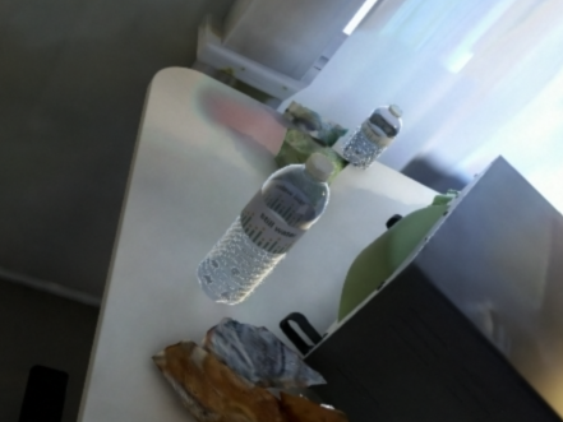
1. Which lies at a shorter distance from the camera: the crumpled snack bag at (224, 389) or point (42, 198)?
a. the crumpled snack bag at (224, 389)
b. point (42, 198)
a.
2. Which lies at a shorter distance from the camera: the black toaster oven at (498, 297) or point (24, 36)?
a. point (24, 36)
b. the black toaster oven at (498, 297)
b.
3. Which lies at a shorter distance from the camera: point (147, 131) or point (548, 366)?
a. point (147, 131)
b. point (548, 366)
b.
